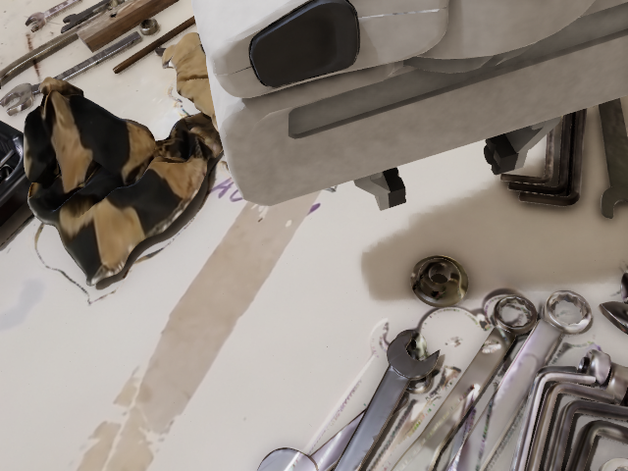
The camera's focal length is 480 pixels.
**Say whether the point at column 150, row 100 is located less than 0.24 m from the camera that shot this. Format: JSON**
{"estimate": false}

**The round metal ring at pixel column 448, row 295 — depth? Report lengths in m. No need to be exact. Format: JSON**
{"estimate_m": 0.32}

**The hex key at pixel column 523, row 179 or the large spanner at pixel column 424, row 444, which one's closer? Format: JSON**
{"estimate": "large spanner"}

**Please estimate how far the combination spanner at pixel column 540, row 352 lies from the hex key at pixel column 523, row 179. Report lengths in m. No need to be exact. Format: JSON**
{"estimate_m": 0.13}

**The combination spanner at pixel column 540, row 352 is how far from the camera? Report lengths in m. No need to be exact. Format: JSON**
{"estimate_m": 0.29}

